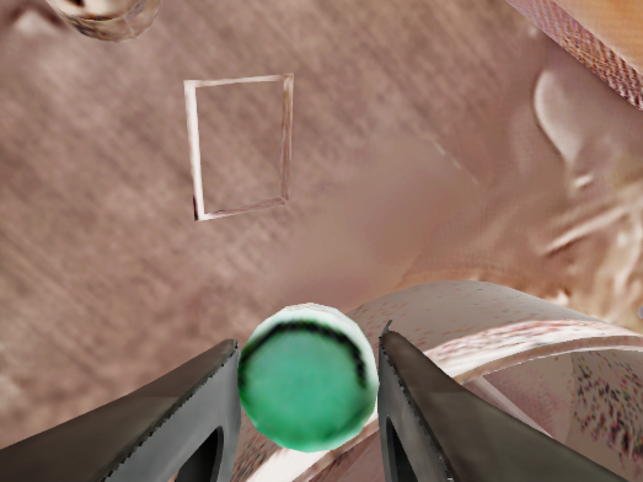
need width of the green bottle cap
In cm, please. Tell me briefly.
About 2.8cm.
